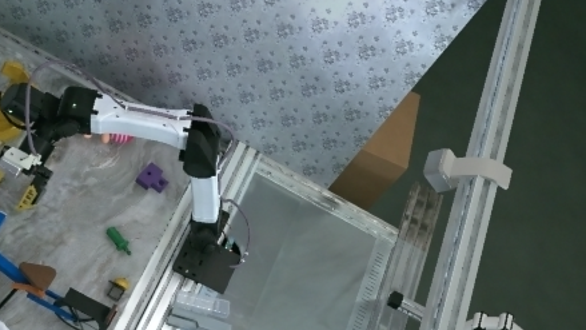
Q: Is the saddle at x=46, y=273 less than 1 metre away from where the picture was taken? Return a boolean.
A: false
Q: What's the depth of the bike at x=74, y=301 in this frame, in m?
A: ~1.69 metres
Q: Let me check the distance from the saddle at x=46, y=273 to the bike at x=74, y=301. (Unit: m)
A: ~0.08 metres
Q: Straight-line distance, the translucent plastic box at x=219, y=309 to pixel x=463, y=185, in m?
A: ~0.93 metres
Q: Say whether the translucent plastic box at x=219, y=309 is located less than 1 metre from the camera that shot this. Return a boolean.
A: false
Q: In this picture, how far from the camera is pixel x=74, y=242, in m?
A: ~1.89 metres
